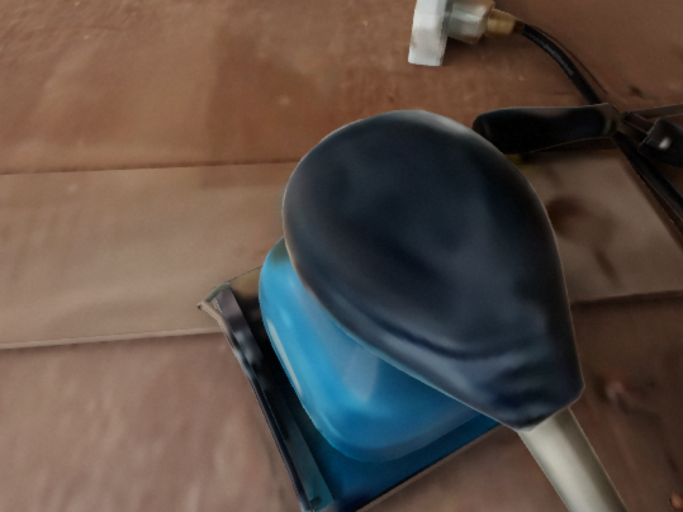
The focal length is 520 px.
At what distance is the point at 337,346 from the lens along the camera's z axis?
0.601 ft

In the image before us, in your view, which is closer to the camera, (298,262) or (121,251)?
(298,262)

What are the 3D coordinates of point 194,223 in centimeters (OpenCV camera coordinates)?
(-8.4, -1.8, 29.2)

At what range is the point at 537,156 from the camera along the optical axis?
0.328 metres

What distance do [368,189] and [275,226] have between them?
5.85 inches

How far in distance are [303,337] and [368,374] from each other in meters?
0.029

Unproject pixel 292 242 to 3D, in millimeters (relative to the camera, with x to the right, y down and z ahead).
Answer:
(-15, -4, 160)

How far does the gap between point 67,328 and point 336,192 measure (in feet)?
0.572

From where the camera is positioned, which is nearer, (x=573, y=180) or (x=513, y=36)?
(x=573, y=180)

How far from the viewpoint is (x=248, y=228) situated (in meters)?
0.290

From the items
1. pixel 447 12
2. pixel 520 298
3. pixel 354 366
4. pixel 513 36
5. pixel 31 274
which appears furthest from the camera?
pixel 513 36

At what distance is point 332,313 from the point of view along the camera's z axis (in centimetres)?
15.5

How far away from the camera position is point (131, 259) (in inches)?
10.88

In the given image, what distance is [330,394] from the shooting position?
18.6cm

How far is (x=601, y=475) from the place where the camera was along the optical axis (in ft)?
0.507

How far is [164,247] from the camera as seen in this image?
0.281 m

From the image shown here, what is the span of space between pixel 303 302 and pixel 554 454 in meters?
0.091
